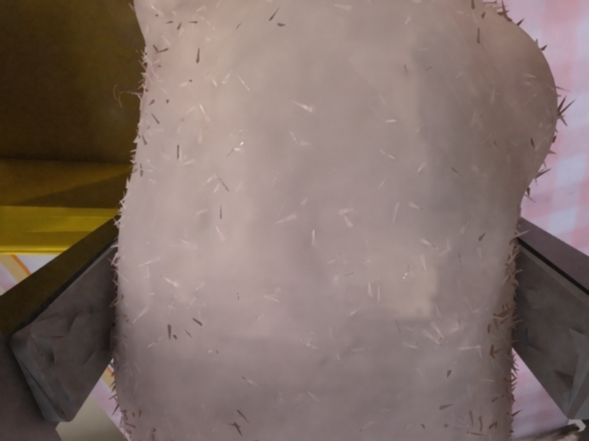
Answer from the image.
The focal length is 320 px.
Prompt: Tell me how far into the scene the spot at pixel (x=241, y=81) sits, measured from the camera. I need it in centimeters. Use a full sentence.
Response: The estimated depth of the spot at pixel (x=241, y=81) from the camera is 3.0 centimeters.

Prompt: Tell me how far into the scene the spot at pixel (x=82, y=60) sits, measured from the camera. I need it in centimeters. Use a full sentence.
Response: The estimated depth of the spot at pixel (x=82, y=60) from the camera is 19.3 centimeters.

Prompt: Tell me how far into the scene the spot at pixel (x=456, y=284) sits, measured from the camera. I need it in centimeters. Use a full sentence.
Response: The estimated depth of the spot at pixel (x=456, y=284) from the camera is 2.9 centimeters.

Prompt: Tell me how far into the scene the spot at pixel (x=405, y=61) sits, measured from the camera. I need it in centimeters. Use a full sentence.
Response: The estimated depth of the spot at pixel (x=405, y=61) from the camera is 2.8 centimeters.

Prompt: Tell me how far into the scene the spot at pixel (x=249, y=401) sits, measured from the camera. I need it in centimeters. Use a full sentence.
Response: The estimated depth of the spot at pixel (x=249, y=401) from the camera is 3.1 centimeters.

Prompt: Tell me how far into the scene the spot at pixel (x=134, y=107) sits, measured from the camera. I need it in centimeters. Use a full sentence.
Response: The estimated depth of the spot at pixel (x=134, y=107) from the camera is 20.8 centimeters.

